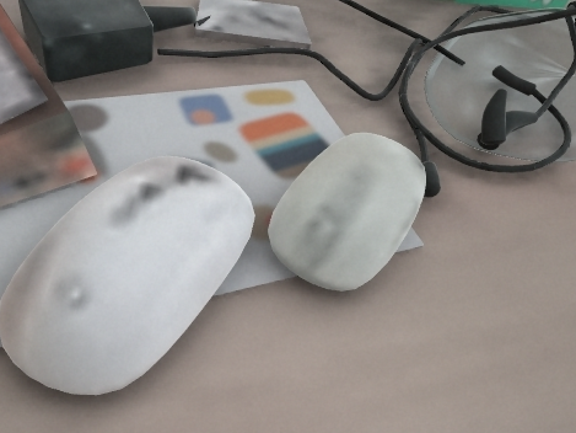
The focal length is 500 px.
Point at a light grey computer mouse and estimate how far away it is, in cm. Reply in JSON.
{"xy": [351, 198], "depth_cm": 22.6}
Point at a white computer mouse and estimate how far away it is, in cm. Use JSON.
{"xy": [129, 304], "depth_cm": 17.6}
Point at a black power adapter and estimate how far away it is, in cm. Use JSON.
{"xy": [68, 38], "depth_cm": 29.0}
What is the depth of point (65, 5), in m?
0.313
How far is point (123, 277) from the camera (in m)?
0.181
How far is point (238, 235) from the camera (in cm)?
21.6
